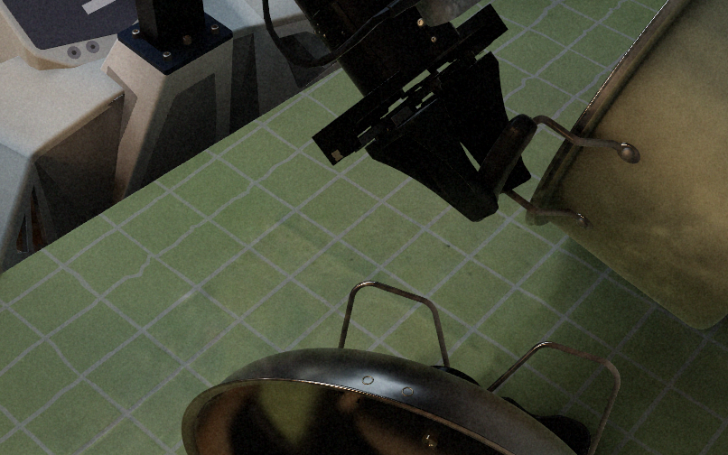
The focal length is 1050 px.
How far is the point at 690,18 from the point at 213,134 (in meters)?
0.55

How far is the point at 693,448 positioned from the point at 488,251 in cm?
19.0

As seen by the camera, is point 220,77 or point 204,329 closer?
point 204,329

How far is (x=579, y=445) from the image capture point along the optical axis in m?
0.62

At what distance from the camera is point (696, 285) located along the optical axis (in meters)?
0.58

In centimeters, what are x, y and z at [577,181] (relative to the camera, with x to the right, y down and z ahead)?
(12.1, -2.6, 59.5)

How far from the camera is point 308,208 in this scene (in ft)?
2.47

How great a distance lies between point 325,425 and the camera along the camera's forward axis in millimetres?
521

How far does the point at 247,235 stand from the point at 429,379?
350 millimetres

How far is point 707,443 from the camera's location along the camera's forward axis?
628 millimetres

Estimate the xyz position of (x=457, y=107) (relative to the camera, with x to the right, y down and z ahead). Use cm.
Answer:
(5.3, -6.7, 59.1)

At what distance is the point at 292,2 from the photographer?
39.35 inches

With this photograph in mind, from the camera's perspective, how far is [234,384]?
16.96 inches

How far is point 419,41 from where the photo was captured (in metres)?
0.55

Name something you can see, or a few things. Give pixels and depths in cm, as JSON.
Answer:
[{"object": "dark grey rack", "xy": [567, 432], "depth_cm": 62.0}]

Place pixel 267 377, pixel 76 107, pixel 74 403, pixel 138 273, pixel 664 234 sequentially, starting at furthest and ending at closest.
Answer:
pixel 76 107 > pixel 138 273 > pixel 74 403 > pixel 664 234 > pixel 267 377

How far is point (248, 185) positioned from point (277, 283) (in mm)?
95

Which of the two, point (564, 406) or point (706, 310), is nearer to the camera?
point (706, 310)
